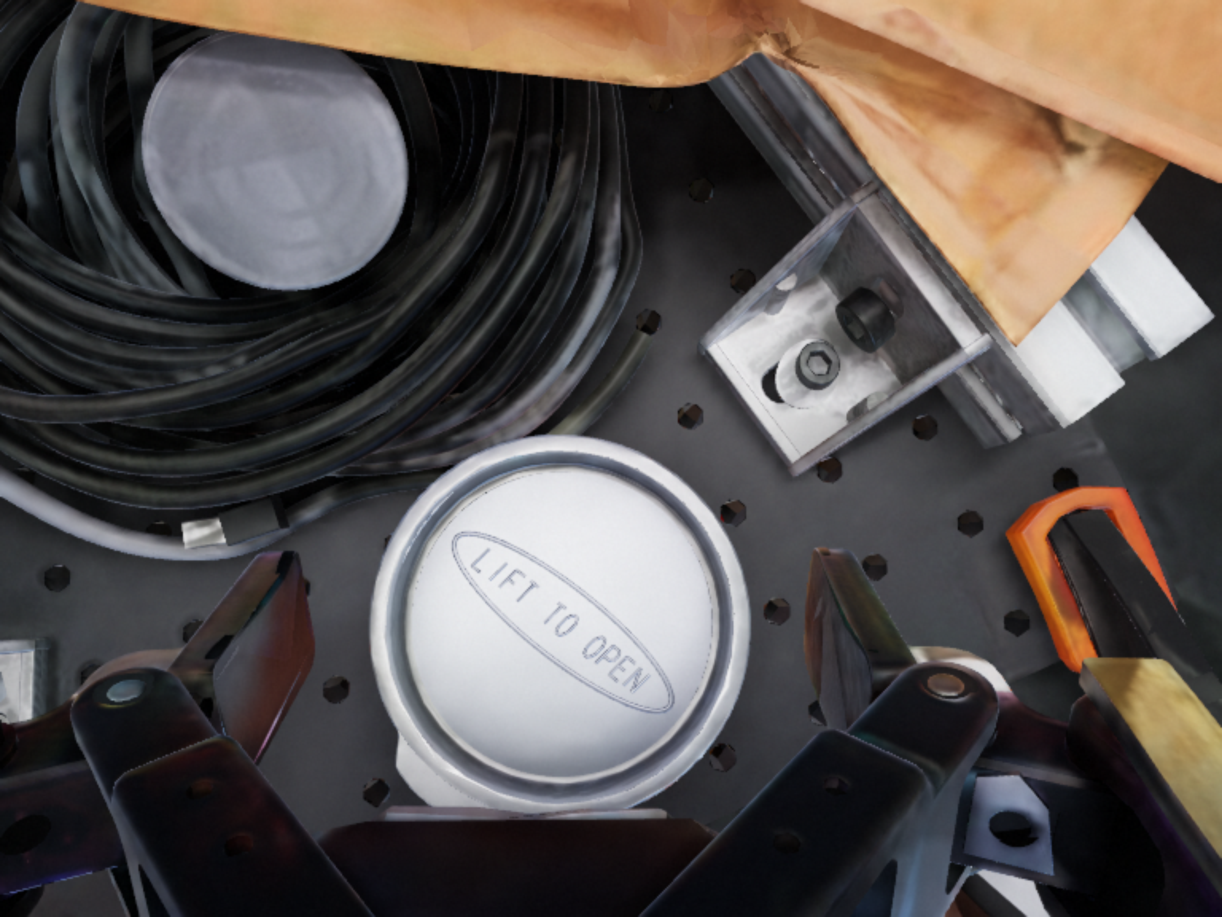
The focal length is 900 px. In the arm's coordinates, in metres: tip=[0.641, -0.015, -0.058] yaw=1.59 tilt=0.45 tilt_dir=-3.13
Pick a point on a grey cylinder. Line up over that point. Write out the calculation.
Grey cylinder: pixel (296, 142)
Where the gripper would land: (570, 564)
Gap right in the picture ~ -0.046 m
Gap up in the picture ~ 0.073 m
Picture right, in the arm's axes = (cos(yaw), sin(yaw)) = (cos(1.59), sin(1.59)) = (-0.019, 1.000)
Picture up, in the arm's axes = (-sin(yaw), cos(yaw)) = (-1.000, -0.019)
Move = gap right * picture right + gap up * picture up = -0.046 * (-0.019, 1.000) + 0.073 * (-1.000, -0.019) = (-0.072, -0.047) m
Goal = tip + move = (0.641, -0.015) + (-0.072, -0.047) = (0.569, -0.062) m
Distance to move = sqrt((-0.072)**2 + (-0.047)**2) = 0.086 m
Lined up before moving (within 0.02 m)? 0.086 >= 0.02, so no
